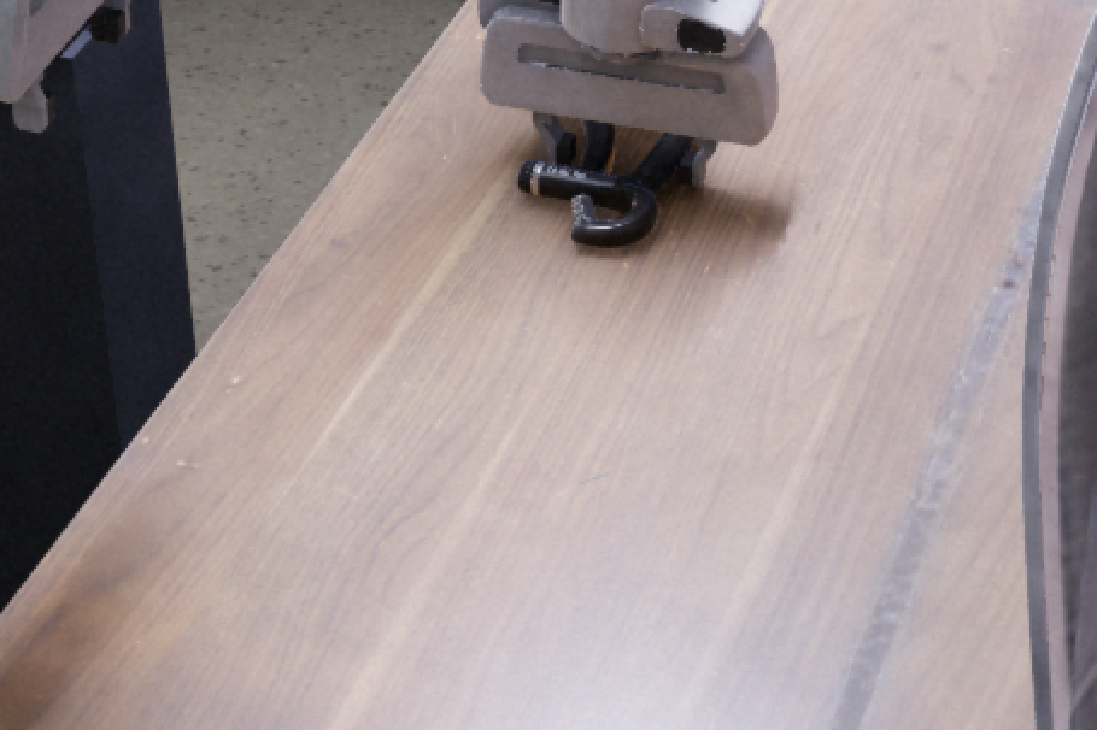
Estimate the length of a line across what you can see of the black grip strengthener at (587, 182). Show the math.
Physical size: about 9.7 cm
Endpoints: (518, 171), (657, 194)
Size in the image = sqrt((657 - 518)^2 + (194 - 171)^2) = 141 px
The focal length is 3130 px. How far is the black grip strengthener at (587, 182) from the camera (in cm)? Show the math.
Depth = focal length * physical size / size in the image = 3130 * 9.7 / 141 = 215.3 cm
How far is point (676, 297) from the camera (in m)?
2.022
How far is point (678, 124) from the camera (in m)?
2.077
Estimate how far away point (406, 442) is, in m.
1.902
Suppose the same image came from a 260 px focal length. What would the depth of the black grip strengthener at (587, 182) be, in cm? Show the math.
Depth = focal length * physical size / size in the image = 260 * 9.7 / 141 = 17.9 cm
